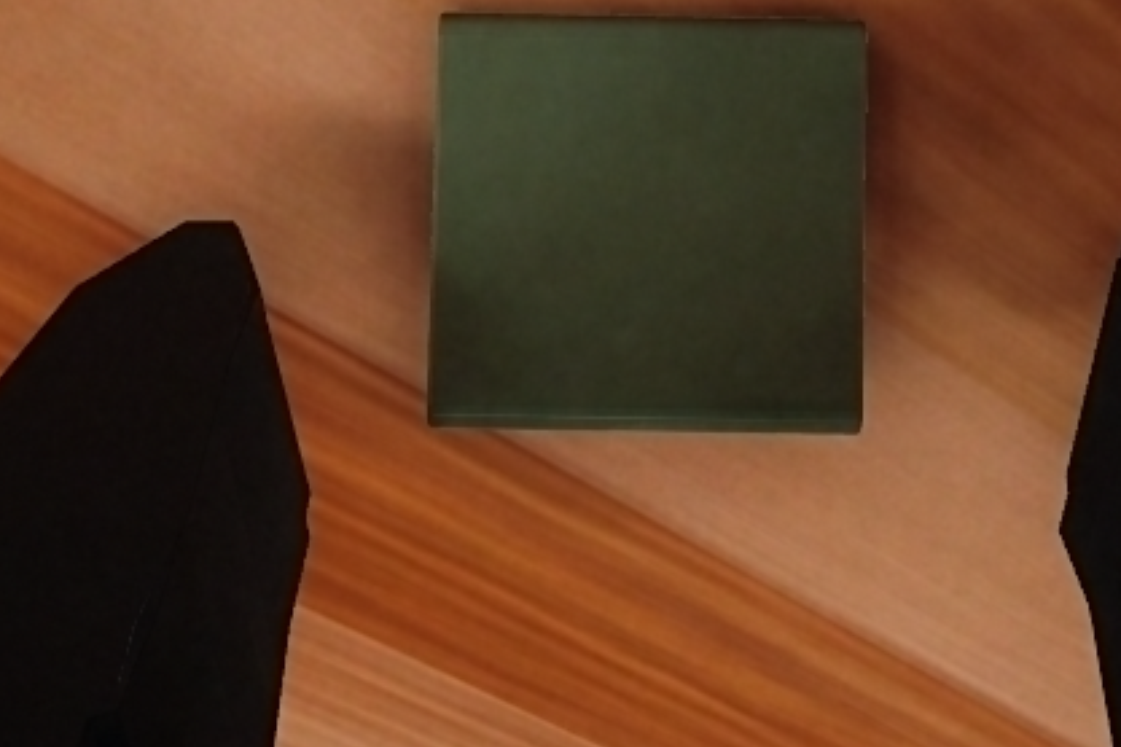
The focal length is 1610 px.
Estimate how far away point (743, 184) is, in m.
0.108
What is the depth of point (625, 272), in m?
0.108
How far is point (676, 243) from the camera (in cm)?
10.8
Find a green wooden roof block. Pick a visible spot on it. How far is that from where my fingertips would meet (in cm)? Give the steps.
Where the fingertips would meet: at (690, 364), depth ≈ 10.7 cm
Green wooden roof block: at (646, 173), depth ≈ 10.8 cm
Forward = object depth - fingertip depth = 10.8 - 10.7 = 0.1 cm
Right of the fingertips ≈ -0.3 cm
Down from the fingertips ≈ -1.3 cm
Total distance = √(forward² + right² + down²) = √(0.1² + (-0.3)² + (-1.3)²) = 1.3 cm
